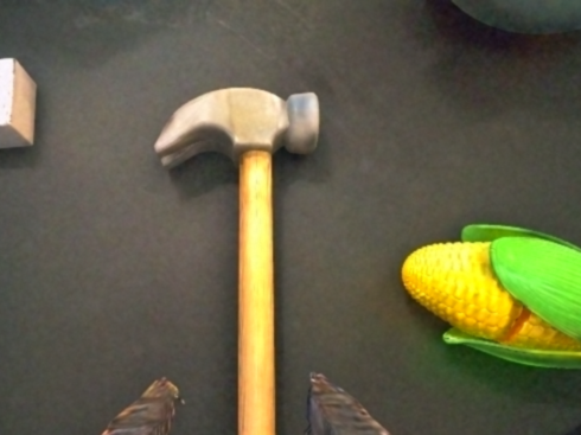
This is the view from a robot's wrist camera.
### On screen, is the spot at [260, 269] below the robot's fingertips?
nope

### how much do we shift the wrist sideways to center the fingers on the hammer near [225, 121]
left by 0.3 inches

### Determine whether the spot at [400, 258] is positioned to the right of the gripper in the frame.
yep

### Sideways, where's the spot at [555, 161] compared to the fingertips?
right by 6.0 inches

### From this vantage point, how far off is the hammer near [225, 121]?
6.7 inches

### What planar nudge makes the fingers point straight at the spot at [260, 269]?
right by 0.3 inches, up by 0.2 inches

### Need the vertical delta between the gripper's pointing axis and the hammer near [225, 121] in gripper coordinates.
up by 2.2 inches

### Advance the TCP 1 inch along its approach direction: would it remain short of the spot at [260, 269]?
yep

